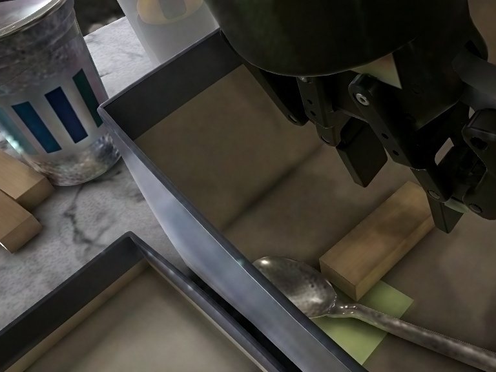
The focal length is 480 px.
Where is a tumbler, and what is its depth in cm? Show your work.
Pixel: (36, 116)
Endpoints: (10, 144), (107, 94)
Size in the image = sqrt((107 - 10)^2 + (144 - 94)^2) = 109 px
Actual size: about 7.2 cm
Depth = focal length * actual size / size in the image = 480 * 7.2 / 109 = 31.7 cm
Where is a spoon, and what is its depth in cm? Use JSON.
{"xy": [307, 294], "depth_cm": 25.2}
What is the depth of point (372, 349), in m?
0.228
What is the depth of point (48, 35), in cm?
28.4
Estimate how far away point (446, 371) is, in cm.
21.7
